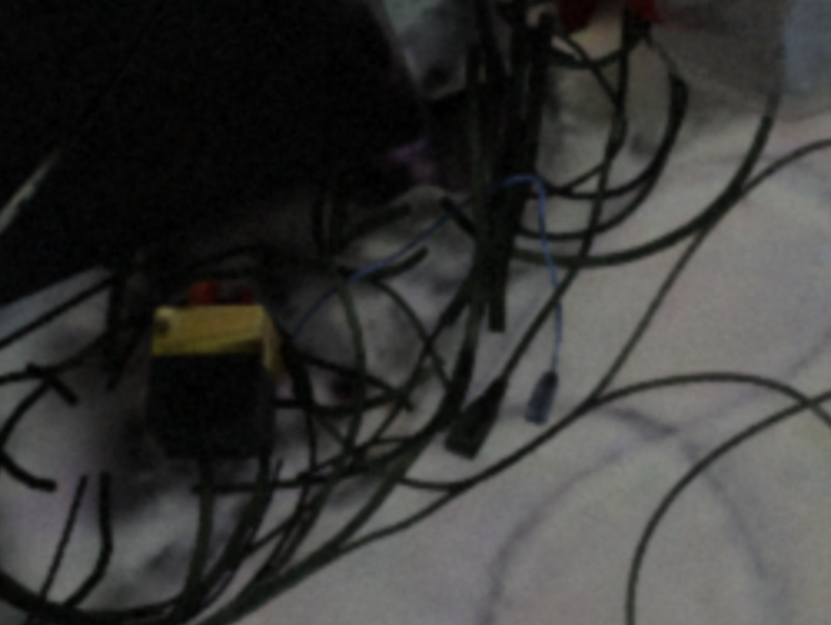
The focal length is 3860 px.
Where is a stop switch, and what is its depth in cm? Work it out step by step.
Position in the image: (227, 407)
Edge pixels: (207, 455), (220, 279)
Size in pixels = sqrt((220 - 207)^2 + (455 - 279)^2) = 176 px
Physical size: about 10.6 cm
Distance = focal length * physical size / size in pixels = 3860 * 10.6 / 176 = 232.5 cm
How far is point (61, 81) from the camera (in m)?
2.198
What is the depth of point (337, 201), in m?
2.389
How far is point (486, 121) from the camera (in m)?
2.395
